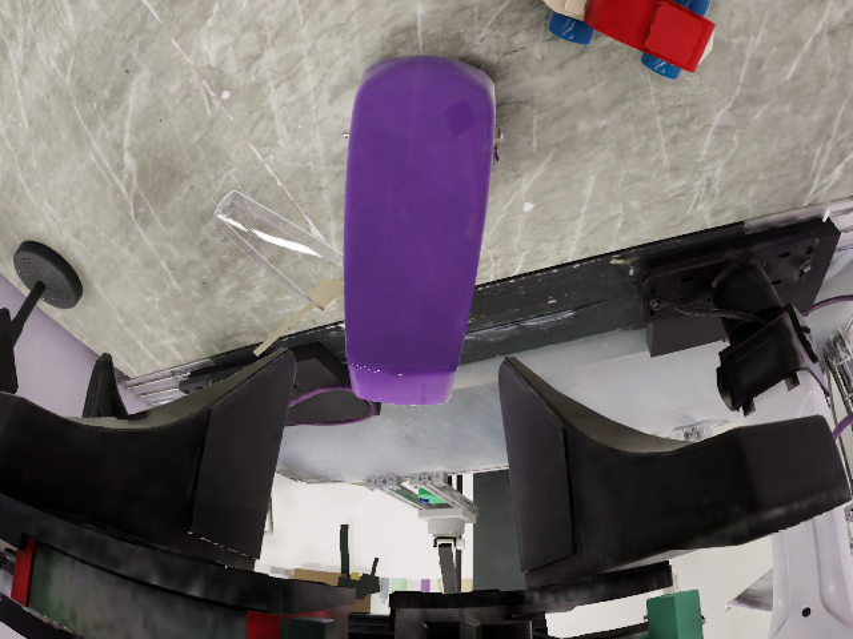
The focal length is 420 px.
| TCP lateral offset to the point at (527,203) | 9 cm to the right |
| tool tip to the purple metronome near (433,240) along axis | 4 cm |
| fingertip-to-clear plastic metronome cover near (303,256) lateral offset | 9 cm to the left |
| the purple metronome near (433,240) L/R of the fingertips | Right |
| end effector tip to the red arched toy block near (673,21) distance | 20 cm |
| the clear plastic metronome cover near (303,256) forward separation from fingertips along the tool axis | 18 cm |
